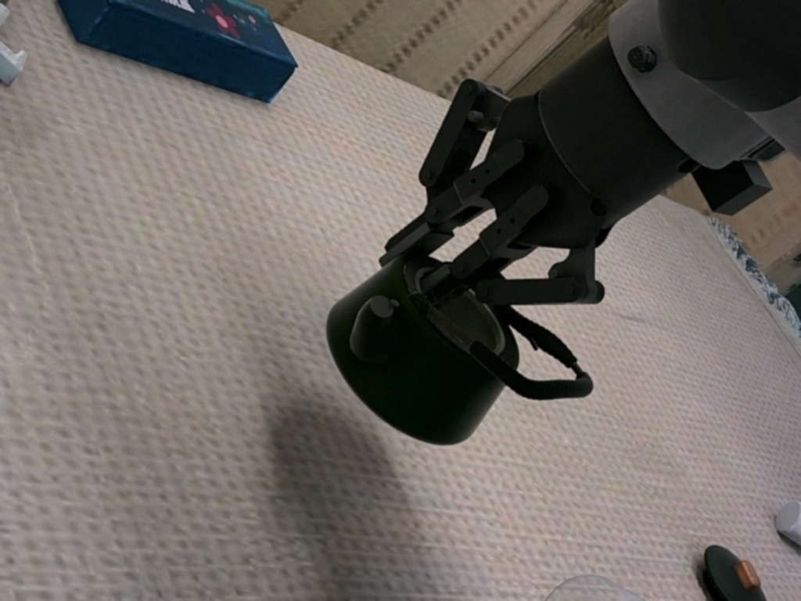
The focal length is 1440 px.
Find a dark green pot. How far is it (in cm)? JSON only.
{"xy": [452, 369], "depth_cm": 69.7}
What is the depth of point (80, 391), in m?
0.66
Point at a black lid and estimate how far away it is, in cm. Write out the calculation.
Pixel: (729, 569)
Edge pixels: (702, 572), (756, 572)
Size in pixels = 756 - 702 = 54 px
True size ≈ 3.6 cm
Distance = focal length × true size / size in pixels = 1440 × 3.6 / 54 = 96.0 cm
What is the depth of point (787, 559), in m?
1.10
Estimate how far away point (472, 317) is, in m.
0.77
